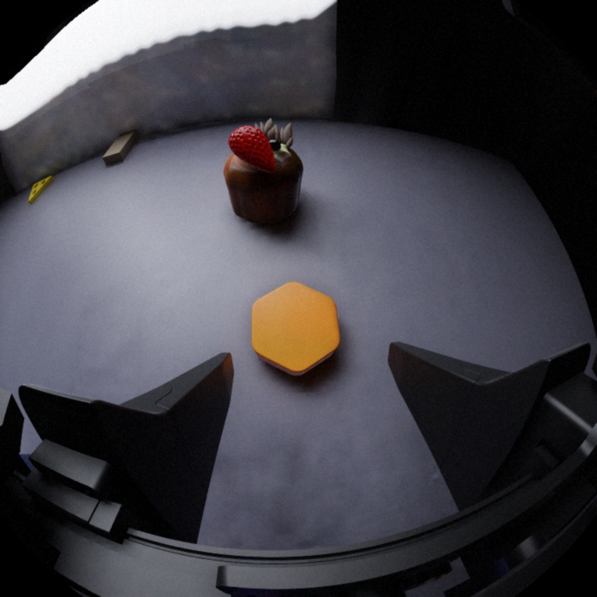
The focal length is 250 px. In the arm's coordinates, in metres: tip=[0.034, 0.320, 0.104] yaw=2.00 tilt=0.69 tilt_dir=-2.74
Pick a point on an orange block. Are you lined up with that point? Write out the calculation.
Orange block: pixel (298, 343)
Spot straight below the gripper: (305, 373)
Offset right in the image ~ -0.005 m
Offset up in the image ~ 0.014 m
Image right, in the arm's axes = (cos(yaw), sin(yaw)) = (cos(2.00), sin(2.00)) = (-0.416, 0.909)
Image up, in the arm's axes = (-sin(yaw), cos(yaw)) = (-0.909, -0.416)
Move = offset right * image right + offset up * image up = -0.005 * (-0.416, 0.909) + 0.014 * (-0.909, -0.416) = (-0.011, -0.010) m
Target = tip + move = (0.034, 0.320) + (-0.011, -0.010) = (0.023, 0.310) m
Length of the move = sqrt((-0.011)**2 + (-0.010)**2) = 0.015 m
Lined up (within 0.02 m)? 0.015 < 0.02, so yes
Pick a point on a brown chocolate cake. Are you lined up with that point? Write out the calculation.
Brown chocolate cake: pixel (265, 167)
Spot straight below the gripper: (305, 373)
Offset right in the image ~ -0.020 m
Offset up in the image ~ 0.109 m
Image right, in the arm's axes = (cos(yaw), sin(yaw)) = (cos(2.00), sin(2.00)) = (-0.416, 0.909)
Image up, in the arm's axes = (-sin(yaw), cos(yaw)) = (-0.909, -0.416)
Move = offset right * image right + offset up * image up = -0.020 * (-0.416, 0.909) + 0.109 * (-0.909, -0.416) = (-0.091, -0.064) m
Target = tip + move = (0.034, 0.320) + (-0.091, -0.064) = (-0.057, 0.256) m
Length of the move = sqrt((-0.091)**2 + (-0.064)**2) = 0.111 m
Lined up (within 0.02 m)? 0.111 >= 0.02, so no
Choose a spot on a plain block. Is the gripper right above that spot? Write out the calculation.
Plain block: pixel (116, 155)
Spot straight below the gripper: (305, 373)
Offset right in the image ~ -0.209 m
Offset up in the image ~ 0.236 m
Image right, in the arm's axes = (cos(yaw), sin(yaw)) = (cos(2.00), sin(2.00)) = (-0.416, 0.909)
Image up, in the arm's axes = (-sin(yaw), cos(yaw)) = (-0.909, -0.416)
Move = offset right * image right + offset up * image up = -0.209 * (-0.416, 0.909) + 0.236 * (-0.909, -0.416) = (-0.128, -0.288) m
Target = tip + move = (0.034, 0.320) + (-0.128, -0.288) = (-0.094, 0.032) m
Length of the move = sqrt((-0.128)**2 + (-0.288)**2) = 0.315 m
Lined up (within 0.02 m)? 0.315 >= 0.02, so no
